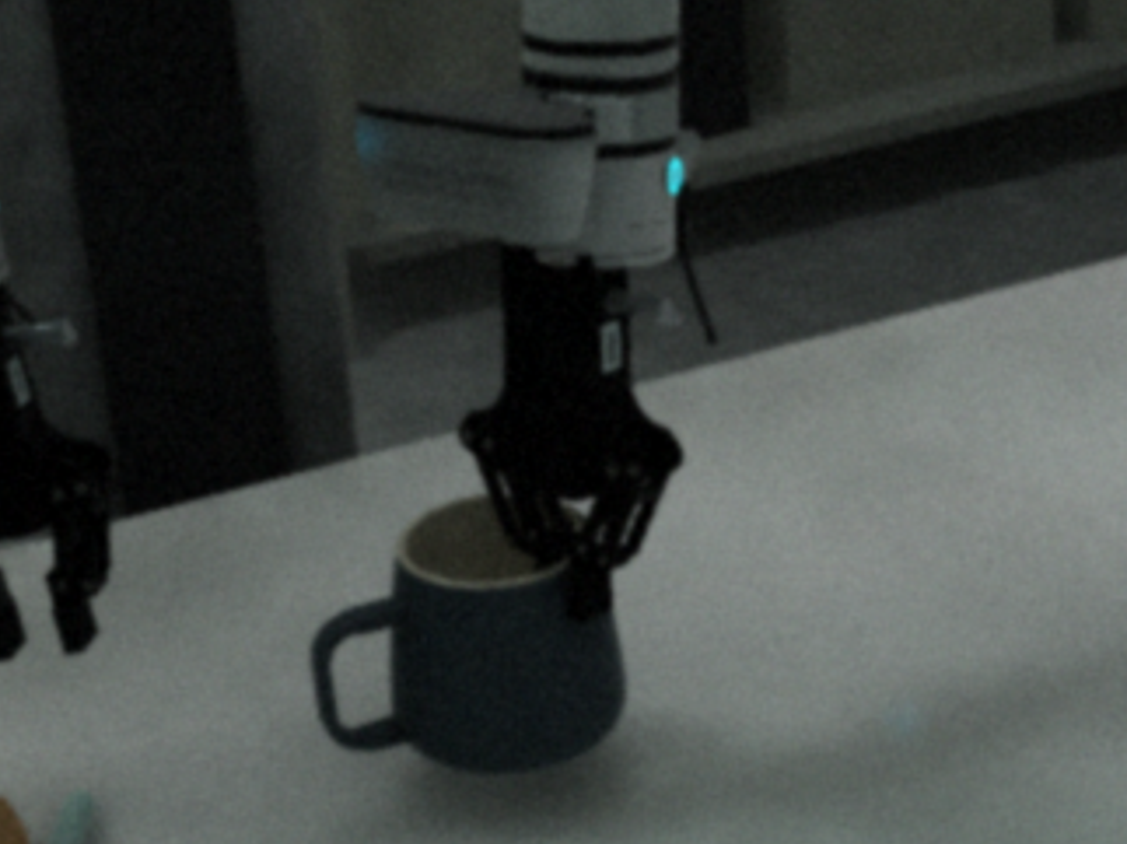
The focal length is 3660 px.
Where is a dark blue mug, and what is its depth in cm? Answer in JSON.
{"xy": [512, 632], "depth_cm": 138.3}
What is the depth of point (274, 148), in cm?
184.2
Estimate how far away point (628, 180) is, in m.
1.331
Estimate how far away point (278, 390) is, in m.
1.896
